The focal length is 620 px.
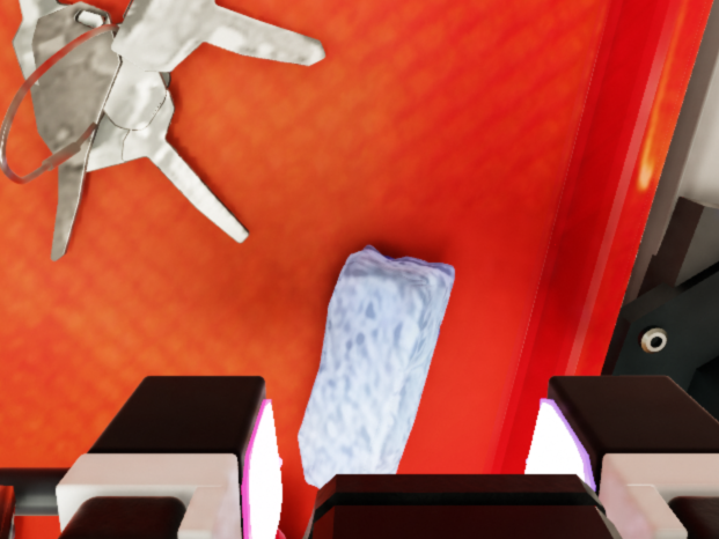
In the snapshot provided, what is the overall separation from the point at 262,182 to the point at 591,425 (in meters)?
0.10

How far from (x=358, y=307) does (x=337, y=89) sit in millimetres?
59

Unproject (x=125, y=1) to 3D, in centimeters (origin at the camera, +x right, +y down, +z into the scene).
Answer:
(-5.9, -6.7, 15.2)

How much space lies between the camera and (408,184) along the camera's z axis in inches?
6.89

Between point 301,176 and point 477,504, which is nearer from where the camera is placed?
point 477,504

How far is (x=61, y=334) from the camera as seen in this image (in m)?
0.18

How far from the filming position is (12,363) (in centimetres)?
18.4

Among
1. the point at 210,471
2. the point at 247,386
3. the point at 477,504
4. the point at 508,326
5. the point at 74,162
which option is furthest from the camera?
the point at 508,326

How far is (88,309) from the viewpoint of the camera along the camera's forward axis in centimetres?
18.0

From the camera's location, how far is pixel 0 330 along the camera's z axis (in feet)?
0.59

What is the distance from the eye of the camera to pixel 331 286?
0.604ft

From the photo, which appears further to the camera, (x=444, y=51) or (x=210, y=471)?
(x=444, y=51)

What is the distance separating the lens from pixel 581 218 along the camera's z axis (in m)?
0.17

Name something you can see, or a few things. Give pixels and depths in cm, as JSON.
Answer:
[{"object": "silver metallic trinket", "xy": [131, 115], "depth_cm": 15.6}, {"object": "blue sponge", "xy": [358, 370], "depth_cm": 16.9}]

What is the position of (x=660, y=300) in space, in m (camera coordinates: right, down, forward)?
(0.086, 0.009, 0.177)

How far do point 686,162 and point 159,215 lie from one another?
6.00 inches

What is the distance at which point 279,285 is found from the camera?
0.599 ft

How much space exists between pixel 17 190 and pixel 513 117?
0.450 feet
